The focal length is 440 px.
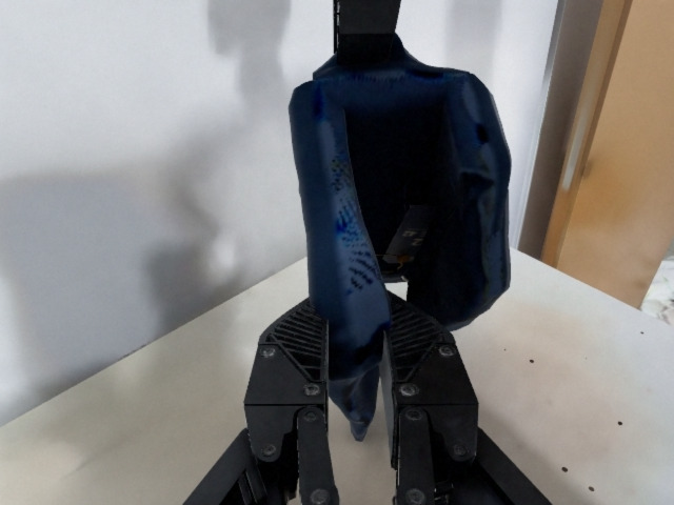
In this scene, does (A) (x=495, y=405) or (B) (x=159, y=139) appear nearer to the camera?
(A) (x=495, y=405)

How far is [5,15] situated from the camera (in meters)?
0.303

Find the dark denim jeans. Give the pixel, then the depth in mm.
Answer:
[414, 165], 276 mm

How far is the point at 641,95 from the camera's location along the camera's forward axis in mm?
965

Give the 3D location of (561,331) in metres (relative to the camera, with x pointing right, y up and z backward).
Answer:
(0.224, -0.079, -0.434)

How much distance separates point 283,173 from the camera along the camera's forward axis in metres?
0.513

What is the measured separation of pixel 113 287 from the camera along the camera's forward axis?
44.2 centimetres

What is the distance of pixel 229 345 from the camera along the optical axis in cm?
46.3

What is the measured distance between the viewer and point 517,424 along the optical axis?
36.4cm

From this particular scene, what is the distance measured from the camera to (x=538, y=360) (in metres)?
0.411

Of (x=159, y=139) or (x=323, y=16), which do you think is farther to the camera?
(x=323, y=16)

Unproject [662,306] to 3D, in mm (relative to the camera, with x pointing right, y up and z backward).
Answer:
(1283, -213, -1716)

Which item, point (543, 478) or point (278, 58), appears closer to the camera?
point (543, 478)

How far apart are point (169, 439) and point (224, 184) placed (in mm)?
254

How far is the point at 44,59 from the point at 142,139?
0.092 meters

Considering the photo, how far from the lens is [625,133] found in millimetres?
1012

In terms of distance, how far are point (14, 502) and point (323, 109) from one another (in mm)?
401

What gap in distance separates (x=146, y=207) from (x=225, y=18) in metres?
0.192
